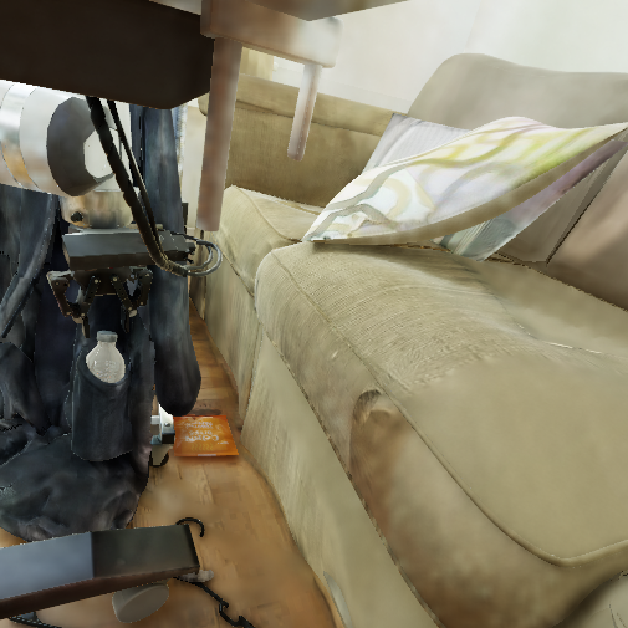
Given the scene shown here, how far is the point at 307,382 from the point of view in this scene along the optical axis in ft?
1.792

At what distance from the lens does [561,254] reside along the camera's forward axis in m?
1.068

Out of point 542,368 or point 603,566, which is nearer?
point 603,566

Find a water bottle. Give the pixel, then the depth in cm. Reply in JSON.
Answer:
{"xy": [102, 366], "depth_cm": 60.0}

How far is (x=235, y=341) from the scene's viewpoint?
3.430 ft

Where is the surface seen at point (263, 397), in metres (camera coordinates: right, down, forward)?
(-0.108, 0.173, 0.806)

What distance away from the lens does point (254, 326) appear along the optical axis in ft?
2.855

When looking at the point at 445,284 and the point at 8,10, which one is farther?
the point at 445,284

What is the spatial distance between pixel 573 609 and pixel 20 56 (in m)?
0.476

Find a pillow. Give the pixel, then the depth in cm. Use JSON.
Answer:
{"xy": [442, 198], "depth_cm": 66.8}

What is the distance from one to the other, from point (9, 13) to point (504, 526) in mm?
422

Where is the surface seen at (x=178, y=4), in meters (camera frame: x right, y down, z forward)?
(-0.088, -0.188, 0.283)

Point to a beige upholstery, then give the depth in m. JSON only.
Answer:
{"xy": [582, 406], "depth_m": 0.396}

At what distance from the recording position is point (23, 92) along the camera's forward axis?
37.3 cm

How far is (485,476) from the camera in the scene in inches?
12.62

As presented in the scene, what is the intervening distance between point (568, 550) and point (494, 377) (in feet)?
0.539

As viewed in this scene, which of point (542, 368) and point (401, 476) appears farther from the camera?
point (542, 368)

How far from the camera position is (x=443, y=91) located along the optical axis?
1427 millimetres

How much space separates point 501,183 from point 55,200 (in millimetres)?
626

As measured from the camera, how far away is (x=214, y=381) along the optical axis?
110.2 cm
